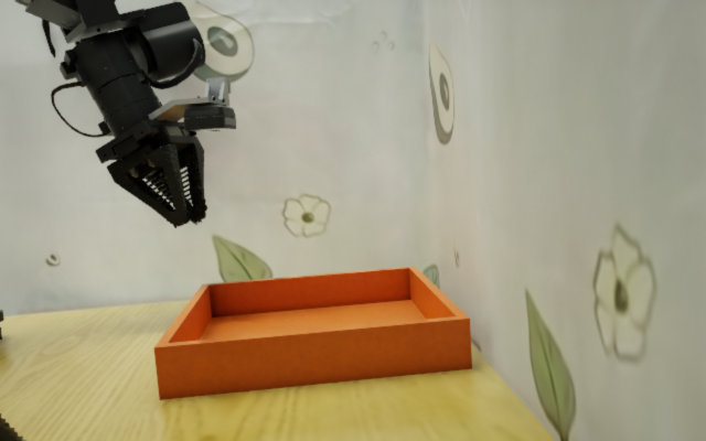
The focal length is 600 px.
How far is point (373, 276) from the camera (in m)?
0.64
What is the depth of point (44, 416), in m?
0.42
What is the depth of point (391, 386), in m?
0.43
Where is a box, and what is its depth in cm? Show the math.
Location: (428, 325)
Opposite edges: (156, 344), (464, 314)
Size in the image = √((464 - 156)² + (344 - 314)²) = 309 px
Real size ≈ 22.8 cm
Depth = focal length × real size / size in the image = 600 × 22.8 / 309 = 44.3 cm
